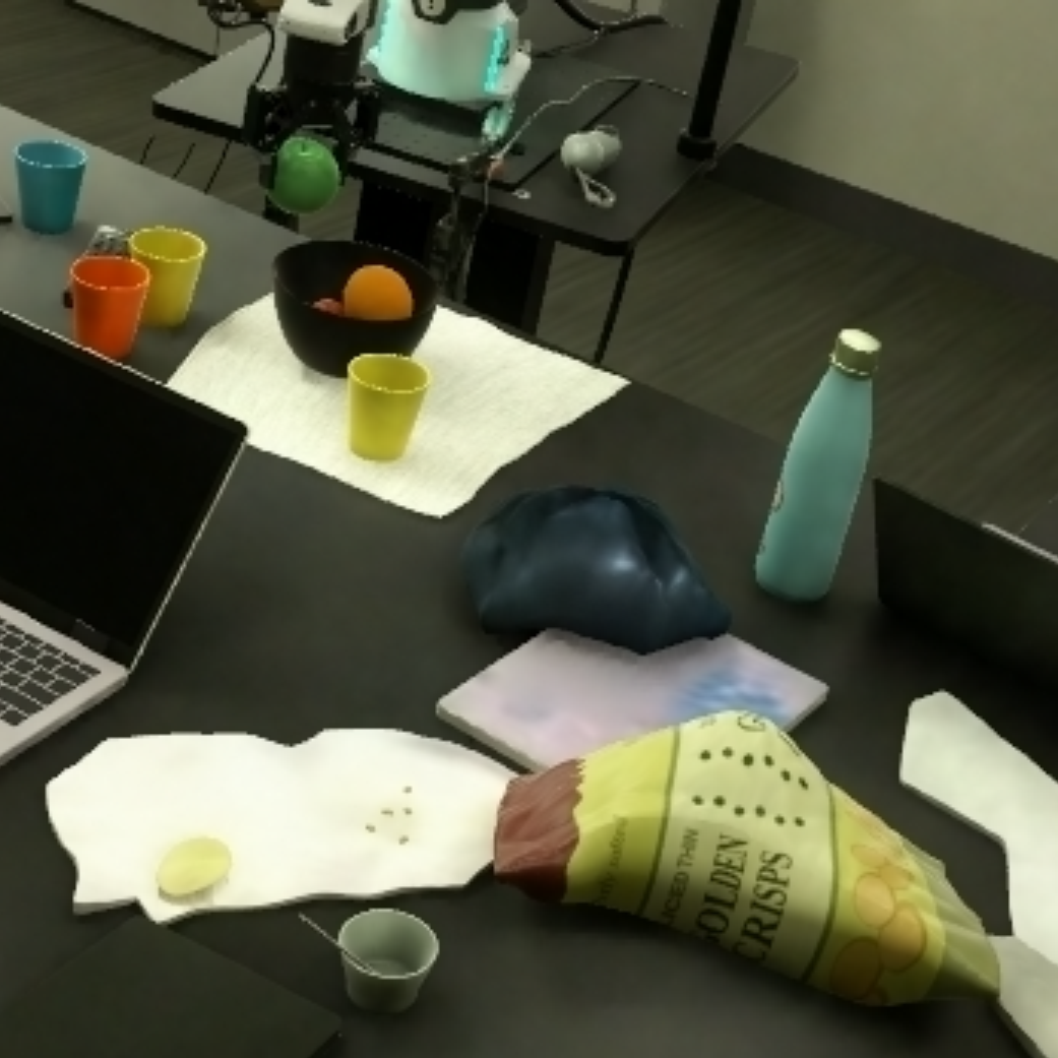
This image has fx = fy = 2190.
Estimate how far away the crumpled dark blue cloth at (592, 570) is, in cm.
184.8
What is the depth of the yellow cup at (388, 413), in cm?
213.0
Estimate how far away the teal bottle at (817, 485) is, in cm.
190.9
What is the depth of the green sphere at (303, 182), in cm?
213.2
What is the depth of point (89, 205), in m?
2.499
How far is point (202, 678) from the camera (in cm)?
174.8
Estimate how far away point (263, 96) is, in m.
2.105
